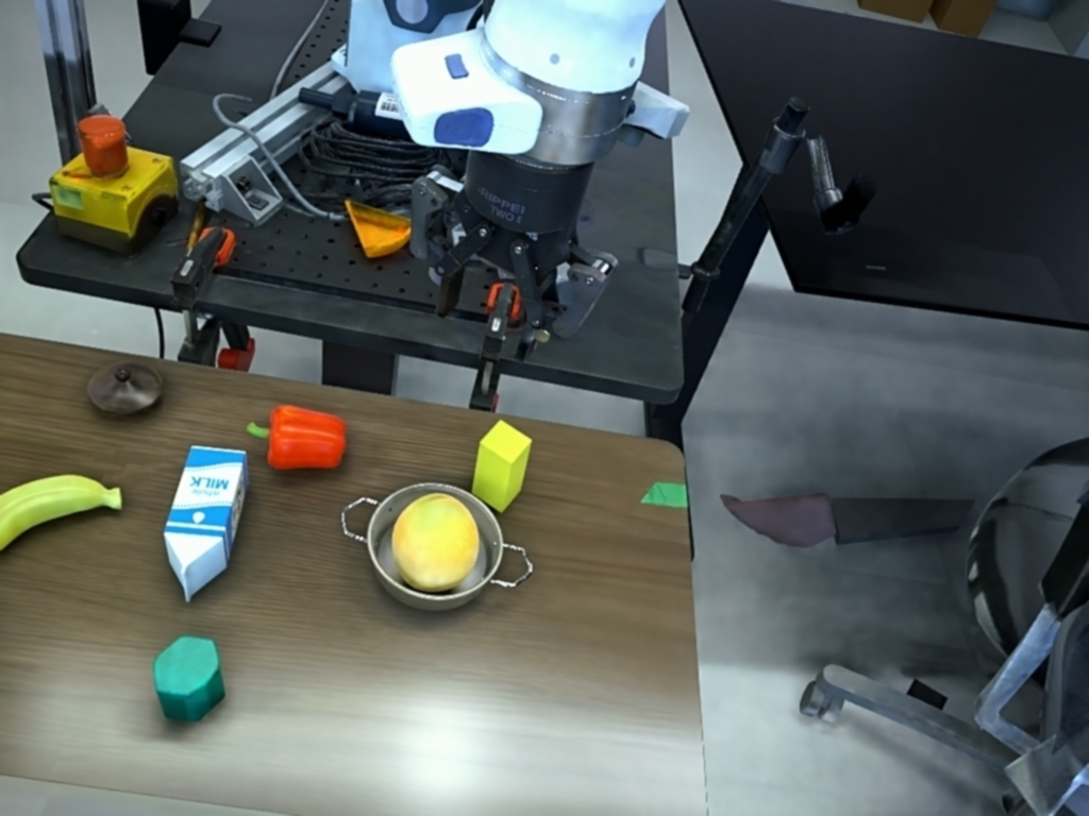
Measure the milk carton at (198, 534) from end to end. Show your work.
Real size ≈ 10.8 cm
Endpoints: (184, 590), (221, 449)
Apparent size = √((221 - 184)² + (590 - 449)²) = 146 px
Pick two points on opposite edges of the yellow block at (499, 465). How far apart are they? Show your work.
Real size ≈ 3.9 cm
Endpoints: (477, 460), (524, 471)
Apparent size = √((524 - 477)² + (471 - 460)²) = 48 px
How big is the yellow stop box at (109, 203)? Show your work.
Real size ≈ 9.5 cm
Endpoints: (90, 242), (138, 149)
Apparent size = √((138 - 90)² + (242 - 149)²) = 105 px
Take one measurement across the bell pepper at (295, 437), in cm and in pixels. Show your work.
Real size ≈ 6.4 cm
Endpoints: (260, 437), (344, 437)
Apparent size = 344 - 260 = 84 px
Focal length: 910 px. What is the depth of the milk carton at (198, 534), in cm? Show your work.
Distance = focal length × real size / apparent size = 910 × 10.8 / 146 = 67.3 cm
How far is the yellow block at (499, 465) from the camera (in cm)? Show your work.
Distance = focal length × real size / apparent size = 910 × 3.9 / 48 = 73.9 cm
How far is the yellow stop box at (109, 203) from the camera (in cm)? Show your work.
Distance = focal length × real size / apparent size = 910 × 9.5 / 105 = 82.3 cm
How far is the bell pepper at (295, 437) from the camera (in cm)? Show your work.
Distance = focal length × real size / apparent size = 910 × 6.4 / 84 = 69.3 cm
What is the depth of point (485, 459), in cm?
70.3
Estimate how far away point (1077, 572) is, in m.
0.891
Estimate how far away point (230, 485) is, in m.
0.653
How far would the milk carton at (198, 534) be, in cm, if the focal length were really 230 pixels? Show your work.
Distance = focal length × real size / apparent size = 230 × 10.8 / 146 = 17.0 cm
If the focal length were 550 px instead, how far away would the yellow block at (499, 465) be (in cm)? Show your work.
Distance = focal length × real size / apparent size = 550 × 3.9 / 48 = 44.7 cm
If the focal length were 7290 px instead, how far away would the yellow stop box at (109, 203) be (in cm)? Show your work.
Distance = focal length × real size / apparent size = 7290 × 9.5 / 105 = 659.6 cm
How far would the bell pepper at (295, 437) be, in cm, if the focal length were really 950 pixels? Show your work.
Distance = focal length × real size / apparent size = 950 × 6.4 / 84 = 72.4 cm
